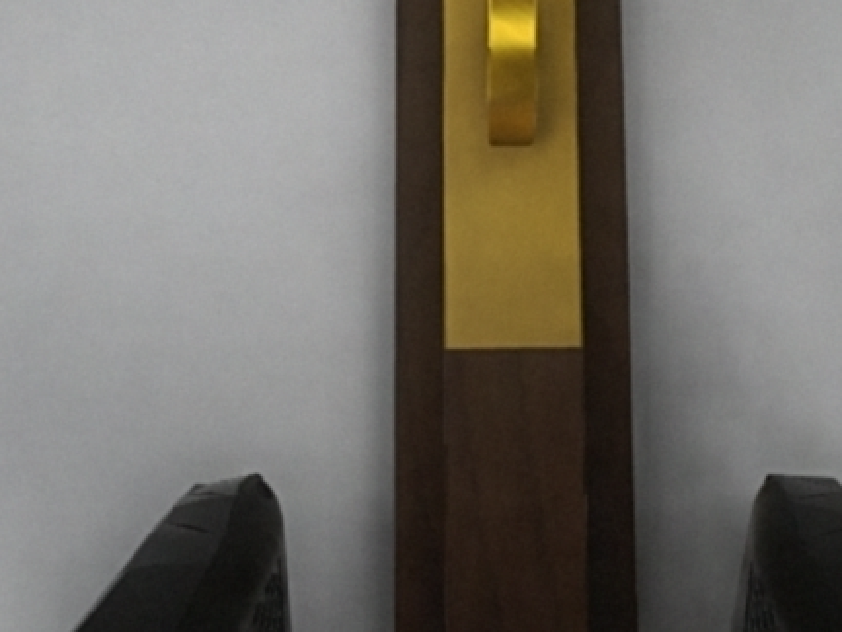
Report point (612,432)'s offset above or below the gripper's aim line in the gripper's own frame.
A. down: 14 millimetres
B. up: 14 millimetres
A
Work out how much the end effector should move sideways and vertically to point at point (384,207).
Left: 11 millimetres, up: 1 millimetre
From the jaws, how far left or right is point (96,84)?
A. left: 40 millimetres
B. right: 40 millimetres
A
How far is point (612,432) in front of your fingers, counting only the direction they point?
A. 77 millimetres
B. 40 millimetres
B
